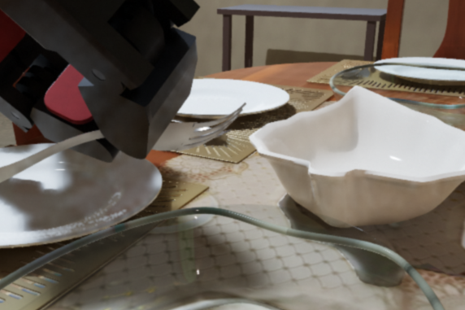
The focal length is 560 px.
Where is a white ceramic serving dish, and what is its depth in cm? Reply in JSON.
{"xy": [352, 174], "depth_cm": 45.6}
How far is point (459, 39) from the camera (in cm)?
137.1
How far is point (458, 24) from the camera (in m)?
1.37
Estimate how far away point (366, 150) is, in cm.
66.5
